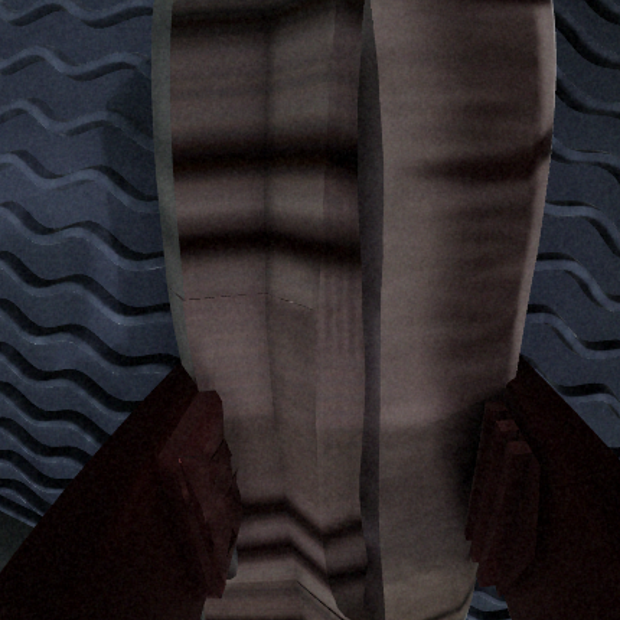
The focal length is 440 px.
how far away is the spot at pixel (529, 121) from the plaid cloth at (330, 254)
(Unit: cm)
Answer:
2.2
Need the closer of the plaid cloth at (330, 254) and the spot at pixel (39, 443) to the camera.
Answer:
plaid cloth at (330, 254)
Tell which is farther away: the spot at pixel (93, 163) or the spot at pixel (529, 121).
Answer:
spot at pixel (93, 163)
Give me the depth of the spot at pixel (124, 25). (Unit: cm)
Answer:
7.4
